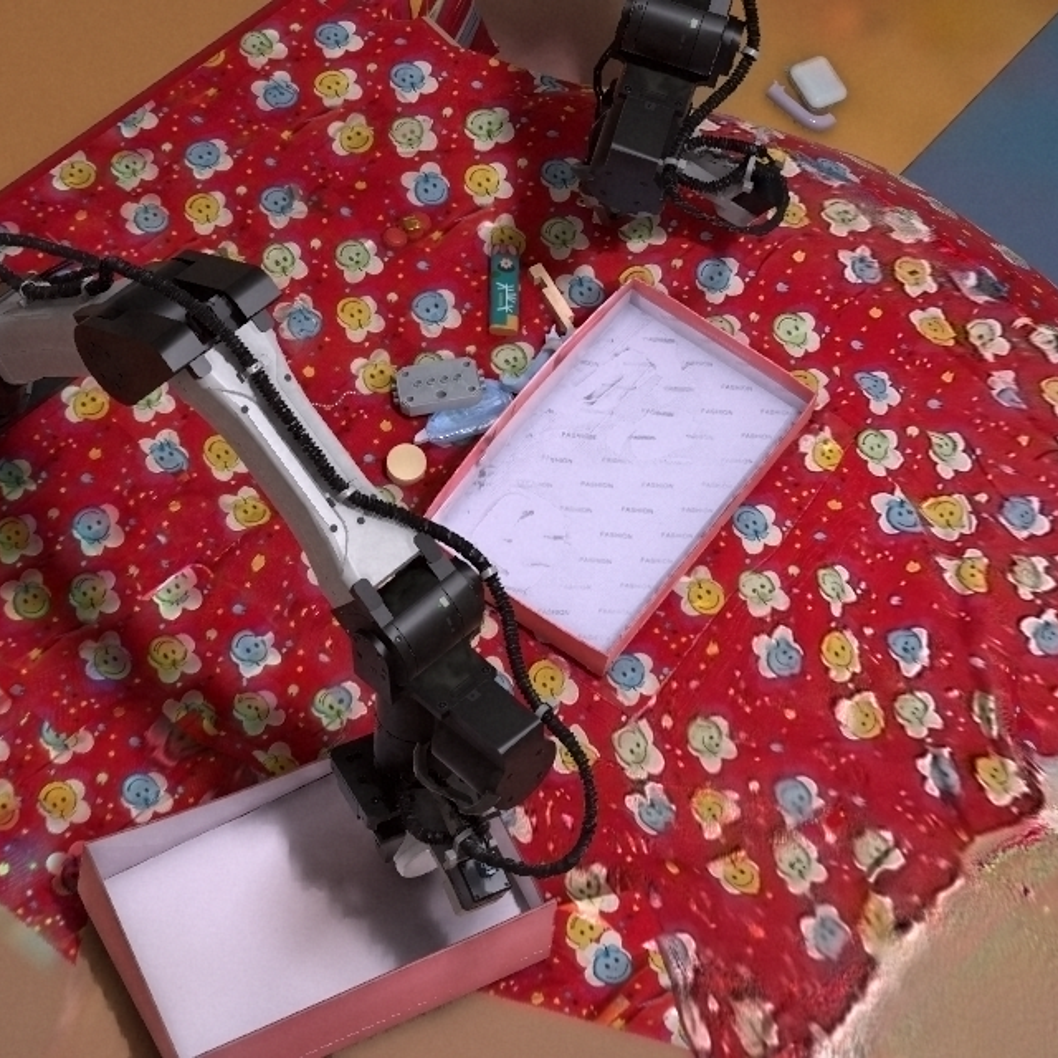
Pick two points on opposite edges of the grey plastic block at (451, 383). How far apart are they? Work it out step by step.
Actual size ≈ 7.0 cm
Edge pixels: (393, 393), (484, 378)
Apparent size = √((484 - 393)² + (393 - 378)²) = 92 px
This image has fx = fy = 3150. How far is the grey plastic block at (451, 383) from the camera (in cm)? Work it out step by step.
Depth = focal length × actual size / apparent size = 3150 × 7.0 / 92 = 239.7 cm
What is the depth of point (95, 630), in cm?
230.1
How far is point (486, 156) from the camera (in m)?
2.51
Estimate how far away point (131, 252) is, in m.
2.45
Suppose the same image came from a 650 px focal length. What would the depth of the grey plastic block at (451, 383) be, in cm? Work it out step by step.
Depth = focal length × actual size / apparent size = 650 × 7.0 / 92 = 49.5 cm
